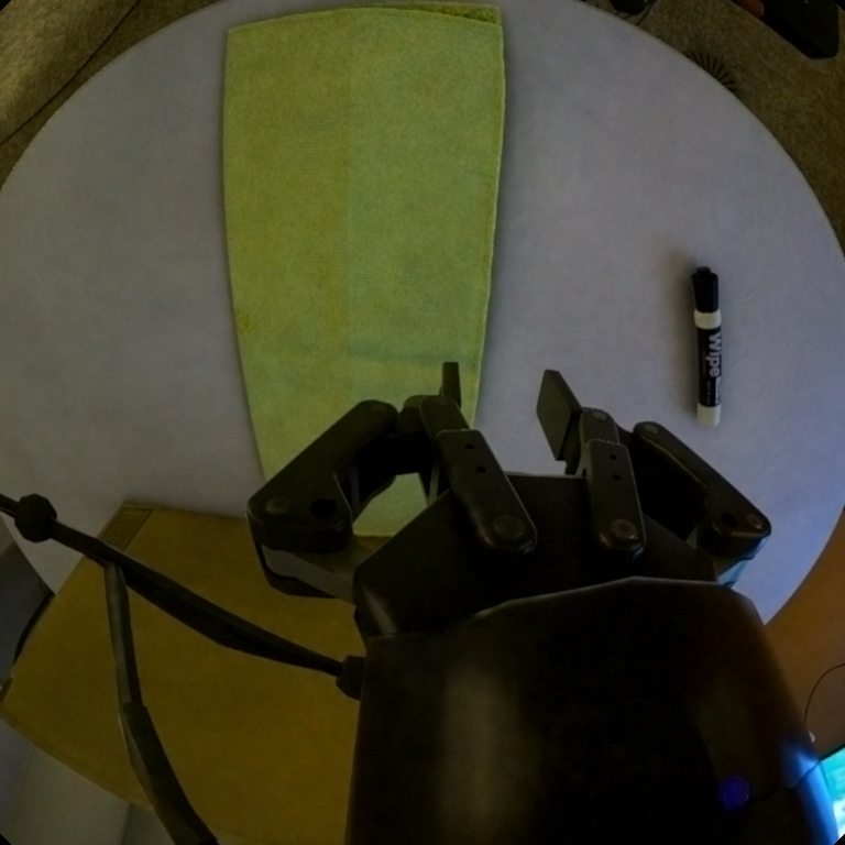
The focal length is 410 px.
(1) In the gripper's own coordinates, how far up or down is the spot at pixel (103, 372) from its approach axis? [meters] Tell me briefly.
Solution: You'd move 0.028 m down.
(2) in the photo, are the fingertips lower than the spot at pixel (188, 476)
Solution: No.
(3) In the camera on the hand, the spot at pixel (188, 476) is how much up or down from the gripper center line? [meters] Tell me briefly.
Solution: Estimate: 0.134 m down.
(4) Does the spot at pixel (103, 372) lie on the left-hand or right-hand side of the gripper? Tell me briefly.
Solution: Should be left.
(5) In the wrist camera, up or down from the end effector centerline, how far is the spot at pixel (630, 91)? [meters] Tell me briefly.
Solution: I'd say 0.156 m up.
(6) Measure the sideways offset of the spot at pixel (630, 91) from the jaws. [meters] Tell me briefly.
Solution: Looks like 0.084 m right.
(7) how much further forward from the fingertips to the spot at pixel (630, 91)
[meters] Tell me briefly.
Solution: About 0.082 m along the axis.
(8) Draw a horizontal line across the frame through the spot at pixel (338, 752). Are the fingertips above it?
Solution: Yes.
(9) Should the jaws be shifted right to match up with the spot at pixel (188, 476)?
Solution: No.
